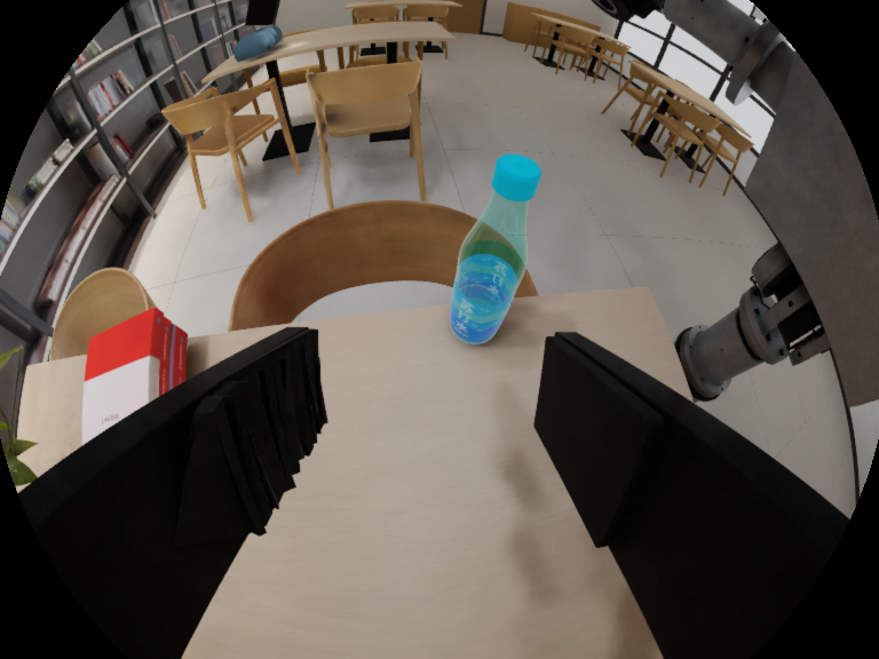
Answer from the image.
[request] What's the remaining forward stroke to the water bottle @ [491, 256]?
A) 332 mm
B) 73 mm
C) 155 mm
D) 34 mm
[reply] C
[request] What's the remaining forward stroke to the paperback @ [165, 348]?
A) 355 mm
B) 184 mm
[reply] B
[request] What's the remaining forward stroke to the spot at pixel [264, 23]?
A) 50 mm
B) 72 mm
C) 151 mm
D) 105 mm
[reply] C
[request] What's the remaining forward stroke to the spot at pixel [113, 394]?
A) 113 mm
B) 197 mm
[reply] A
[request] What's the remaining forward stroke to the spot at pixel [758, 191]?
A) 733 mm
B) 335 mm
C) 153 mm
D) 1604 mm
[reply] C
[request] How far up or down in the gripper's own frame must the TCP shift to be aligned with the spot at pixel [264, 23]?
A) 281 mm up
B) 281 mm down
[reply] A
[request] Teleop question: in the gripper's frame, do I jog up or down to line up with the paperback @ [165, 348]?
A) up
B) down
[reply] B
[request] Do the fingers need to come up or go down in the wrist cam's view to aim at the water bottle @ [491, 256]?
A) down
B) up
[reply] B
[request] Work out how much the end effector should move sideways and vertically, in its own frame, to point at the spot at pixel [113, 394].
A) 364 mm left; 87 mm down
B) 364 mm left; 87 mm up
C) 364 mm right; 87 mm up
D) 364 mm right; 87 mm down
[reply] A
